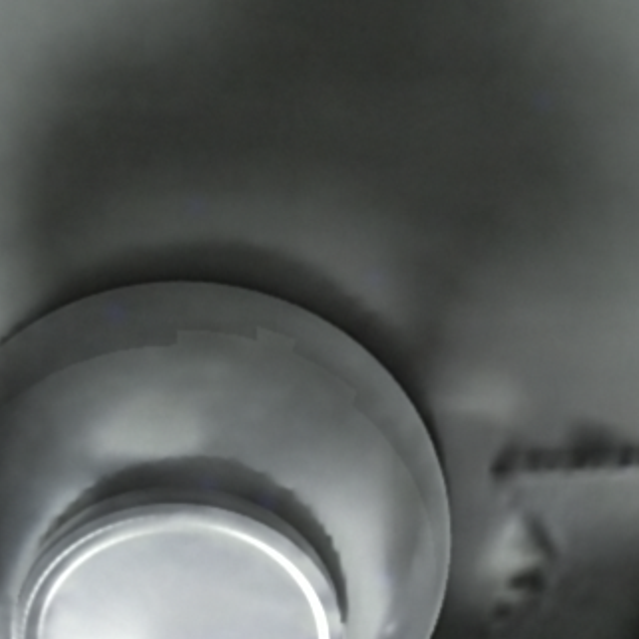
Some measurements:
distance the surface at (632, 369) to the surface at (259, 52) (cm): 14.9
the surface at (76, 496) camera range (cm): 11.7
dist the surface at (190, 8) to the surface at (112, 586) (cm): 14.9
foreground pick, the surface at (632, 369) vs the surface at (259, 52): surface at (259, 52)
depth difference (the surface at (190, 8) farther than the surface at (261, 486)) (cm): 3.3
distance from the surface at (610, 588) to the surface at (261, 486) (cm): 14.8
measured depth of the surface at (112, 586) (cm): 11.2
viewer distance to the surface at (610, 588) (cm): 19.2
